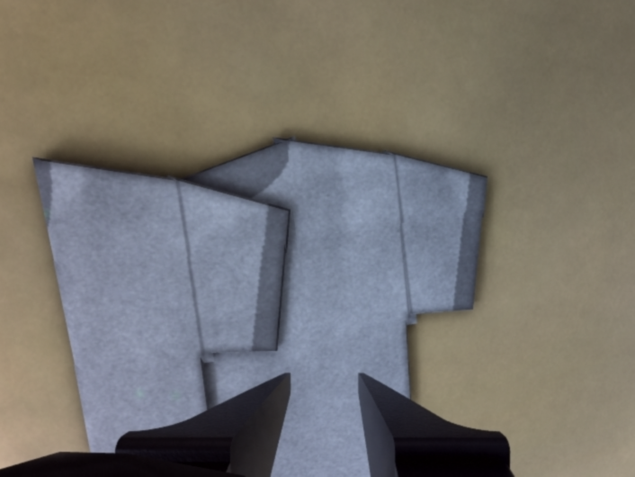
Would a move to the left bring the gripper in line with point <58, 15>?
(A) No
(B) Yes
B
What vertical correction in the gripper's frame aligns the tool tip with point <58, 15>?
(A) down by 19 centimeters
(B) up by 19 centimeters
B
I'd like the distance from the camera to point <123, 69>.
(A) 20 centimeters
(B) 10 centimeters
A
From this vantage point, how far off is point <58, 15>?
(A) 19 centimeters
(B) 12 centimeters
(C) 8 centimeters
A
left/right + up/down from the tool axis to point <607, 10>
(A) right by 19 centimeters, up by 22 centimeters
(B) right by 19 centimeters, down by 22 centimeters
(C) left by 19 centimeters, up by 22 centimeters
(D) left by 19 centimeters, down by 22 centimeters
A
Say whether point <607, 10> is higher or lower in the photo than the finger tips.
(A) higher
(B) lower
A
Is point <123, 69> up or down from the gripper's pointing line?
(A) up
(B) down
A
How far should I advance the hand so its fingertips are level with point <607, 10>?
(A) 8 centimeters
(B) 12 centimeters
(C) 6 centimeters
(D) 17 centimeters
A
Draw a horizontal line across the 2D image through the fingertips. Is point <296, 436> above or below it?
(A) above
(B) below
B
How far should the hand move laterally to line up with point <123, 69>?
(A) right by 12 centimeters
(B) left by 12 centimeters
B
